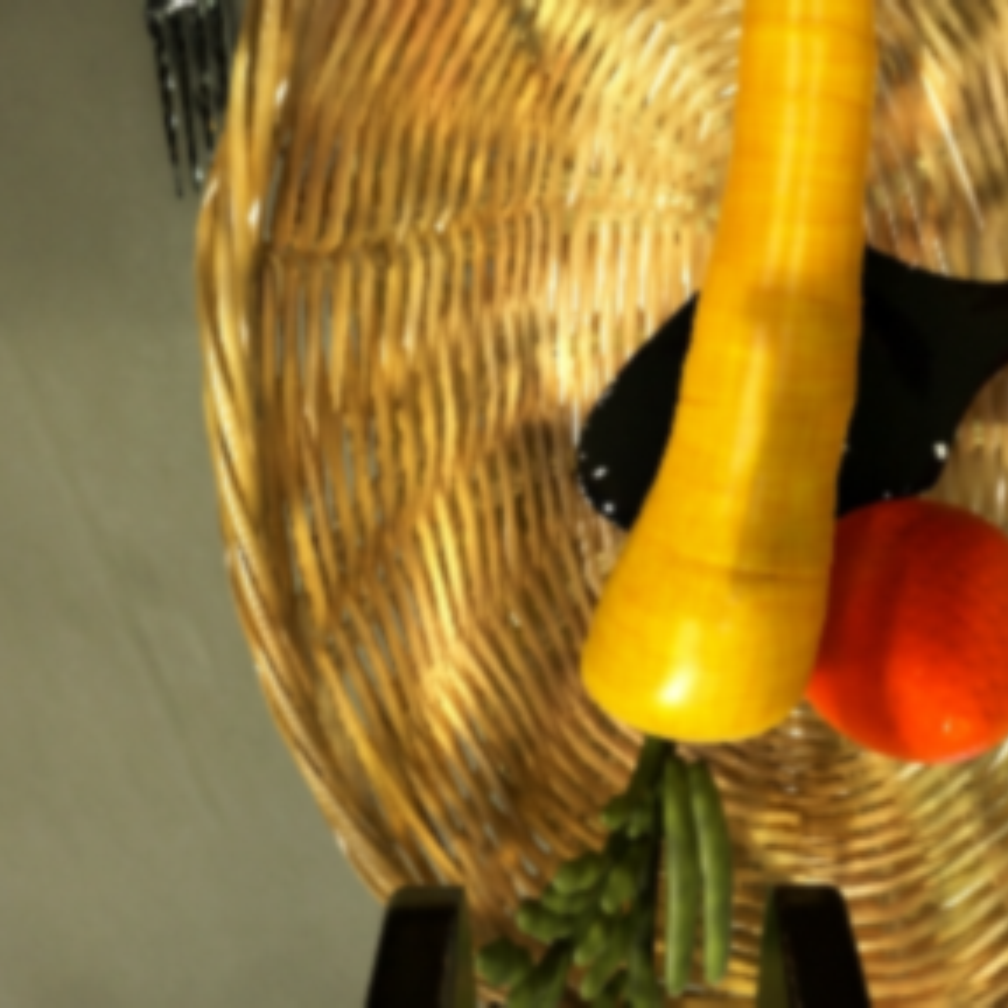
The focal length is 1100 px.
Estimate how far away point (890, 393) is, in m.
0.193
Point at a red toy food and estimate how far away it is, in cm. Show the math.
Pixel: (911, 614)
Endpoints: (911, 762), (954, 504)
Apparent span = sqrt((954 - 911)**2 + (762 - 504)**2) = 262 px
Real span ~ 4.4 cm
Distance = focal length * real span / apparent span = 1100 * 4.4 / 262 = 18.5 cm
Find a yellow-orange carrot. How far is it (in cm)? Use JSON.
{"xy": [712, 544], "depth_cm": 16.7}
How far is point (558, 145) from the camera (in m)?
0.191
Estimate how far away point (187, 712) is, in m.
0.403
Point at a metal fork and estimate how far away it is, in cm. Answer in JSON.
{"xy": [201, 22], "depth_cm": 28.4}
